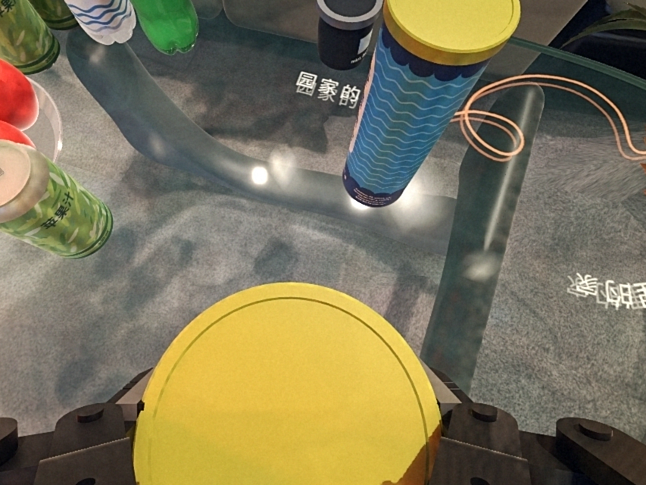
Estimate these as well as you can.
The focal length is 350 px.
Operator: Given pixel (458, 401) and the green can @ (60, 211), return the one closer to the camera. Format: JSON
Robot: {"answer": "pixel (458, 401)"}
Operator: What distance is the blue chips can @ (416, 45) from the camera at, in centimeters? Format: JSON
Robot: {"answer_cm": 18.5}
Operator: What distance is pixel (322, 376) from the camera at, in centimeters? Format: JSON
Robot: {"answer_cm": 8.4}
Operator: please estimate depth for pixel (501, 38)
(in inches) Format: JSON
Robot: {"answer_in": 7.3}
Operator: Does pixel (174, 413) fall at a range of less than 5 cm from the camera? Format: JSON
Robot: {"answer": false}
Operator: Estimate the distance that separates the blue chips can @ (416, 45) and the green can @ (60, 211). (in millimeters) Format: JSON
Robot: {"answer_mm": 277}
